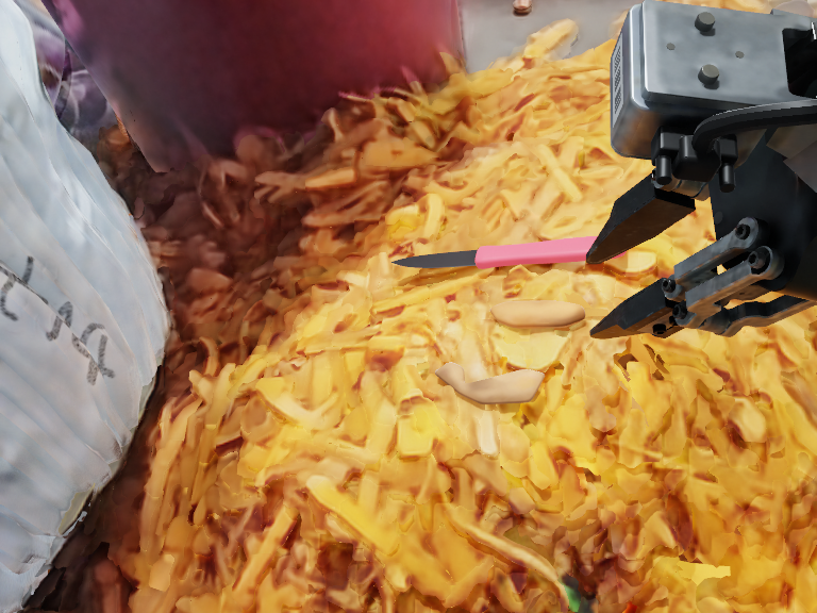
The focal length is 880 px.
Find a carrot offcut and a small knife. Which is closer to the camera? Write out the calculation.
Carrot offcut: pixel (481, 393), depth: about 50.3 cm
Small knife: pixel (565, 250), depth: about 55.6 cm
Comparison: 50.3 < 55.6
Answer: carrot offcut
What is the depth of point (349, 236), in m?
0.78
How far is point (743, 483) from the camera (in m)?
0.55
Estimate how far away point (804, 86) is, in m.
0.27
